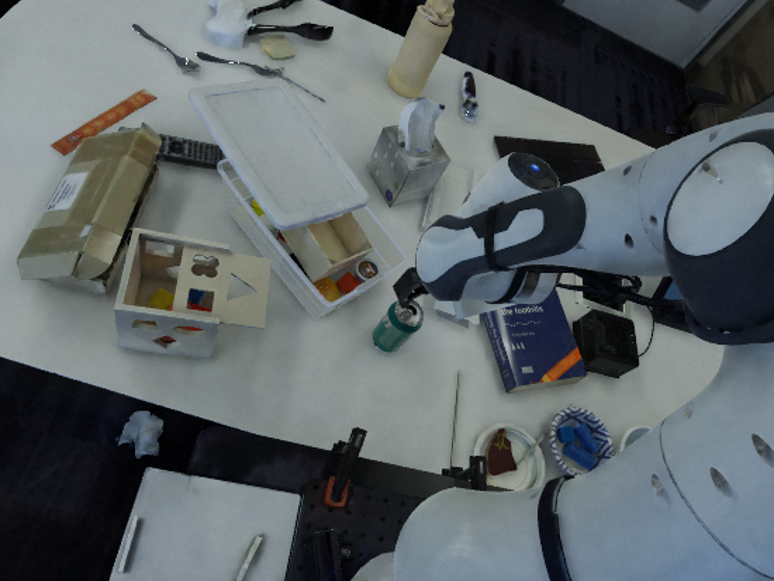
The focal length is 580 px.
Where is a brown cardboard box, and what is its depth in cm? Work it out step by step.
Location: (123, 163)
Edge pixels: (58, 284), (126, 129)
Size in pixels = √((126 − 58)² + (284 − 129)²) = 169 px
Physical size ≈ 27.7 cm
Distance = focal length × physical size ÷ size in pixels = 580 × 27.7 ÷ 169 = 95.1 cm
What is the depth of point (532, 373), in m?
1.166
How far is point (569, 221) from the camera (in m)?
0.497
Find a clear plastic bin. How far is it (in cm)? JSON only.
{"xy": [289, 270], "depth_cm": 101.6}
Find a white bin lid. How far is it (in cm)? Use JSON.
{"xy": [289, 180], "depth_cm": 103.3}
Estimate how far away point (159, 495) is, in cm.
70.9
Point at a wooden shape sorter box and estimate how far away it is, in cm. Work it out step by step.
Location: (147, 265)
Edge pixels: (182, 355), (203, 240)
Size in pixels = √((203 − 182)² + (355 − 240)²) = 117 px
Physical size ≈ 19.2 cm
Distance = focal length × physical size ÷ size in pixels = 580 × 19.2 ÷ 117 = 95.2 cm
